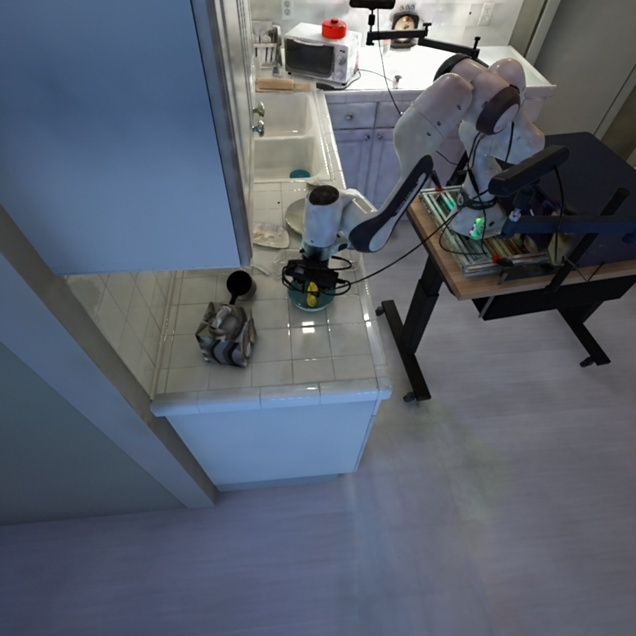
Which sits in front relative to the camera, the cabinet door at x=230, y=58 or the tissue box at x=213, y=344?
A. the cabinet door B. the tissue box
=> A. the cabinet door
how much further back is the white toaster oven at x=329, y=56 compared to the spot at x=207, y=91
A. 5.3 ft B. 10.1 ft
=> A. 5.3 ft
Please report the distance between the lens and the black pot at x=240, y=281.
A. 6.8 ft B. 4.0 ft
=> B. 4.0 ft
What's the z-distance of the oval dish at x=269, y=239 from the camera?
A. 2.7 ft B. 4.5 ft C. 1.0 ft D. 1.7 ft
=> B. 4.5 ft
